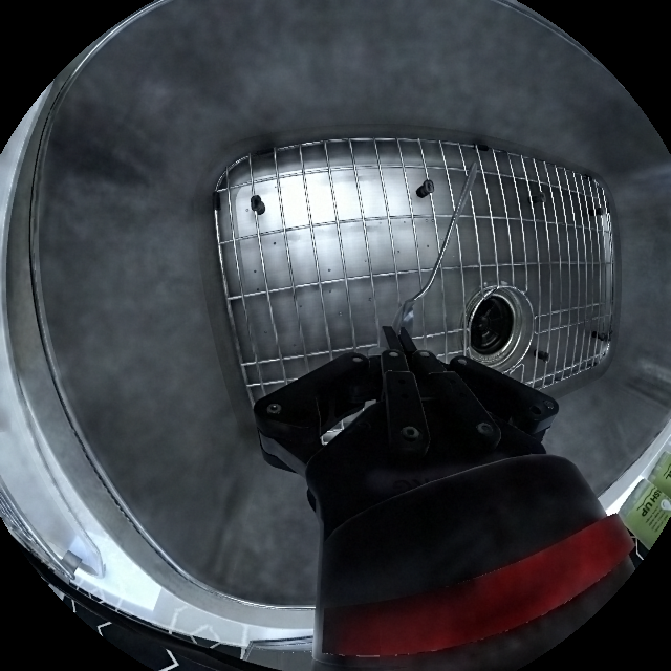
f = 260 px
| the sink grid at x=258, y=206 side-to-side offset from the jaws (mm; use signs: + is right) | -118 |
| range to the sink grid (mm) | 236 |
